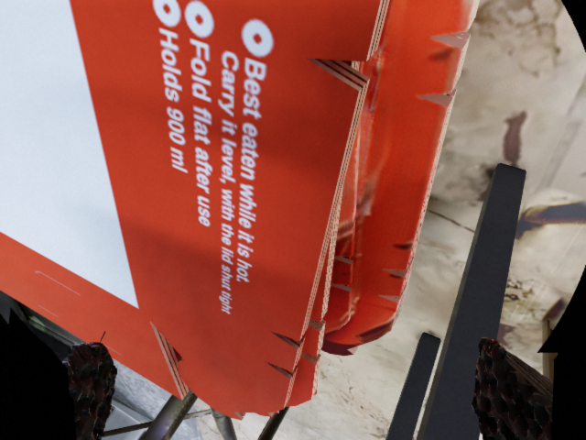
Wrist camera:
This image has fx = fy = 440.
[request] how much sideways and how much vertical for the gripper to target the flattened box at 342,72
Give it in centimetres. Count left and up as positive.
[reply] (-1.0, 6.9)
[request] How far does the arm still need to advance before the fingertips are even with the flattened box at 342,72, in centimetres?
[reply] 0.8
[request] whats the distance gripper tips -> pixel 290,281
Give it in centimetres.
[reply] 2.3
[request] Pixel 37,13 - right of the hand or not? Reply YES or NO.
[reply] NO
